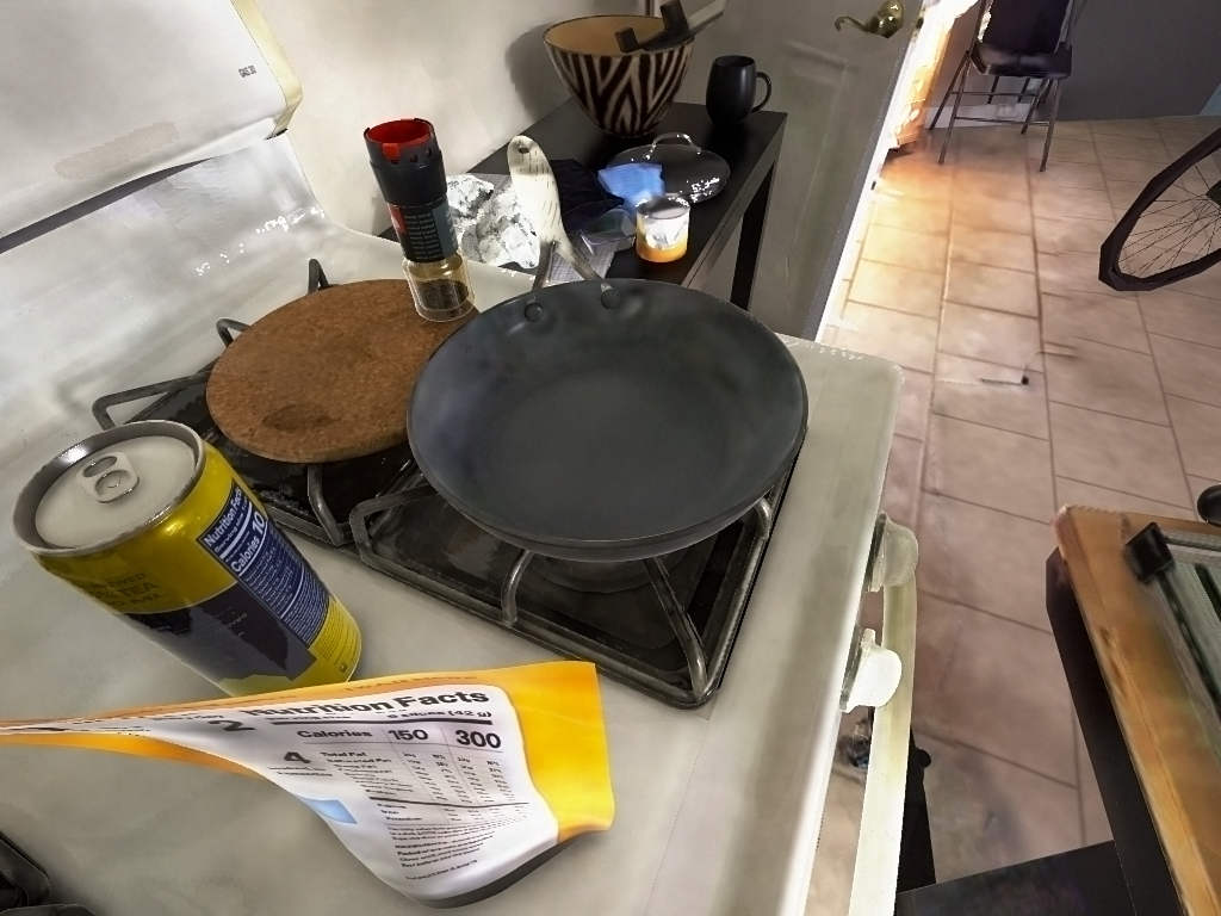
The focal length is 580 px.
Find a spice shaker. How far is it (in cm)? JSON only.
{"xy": [420, 155], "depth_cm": 32.7}
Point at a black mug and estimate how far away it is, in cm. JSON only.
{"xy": [741, 70], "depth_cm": 111.5}
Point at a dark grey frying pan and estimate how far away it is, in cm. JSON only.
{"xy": [543, 429], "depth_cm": 34.1}
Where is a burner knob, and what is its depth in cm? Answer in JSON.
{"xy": [878, 675], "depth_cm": 33.4}
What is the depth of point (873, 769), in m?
0.375
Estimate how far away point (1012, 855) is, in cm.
97.3
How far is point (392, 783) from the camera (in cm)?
15.5
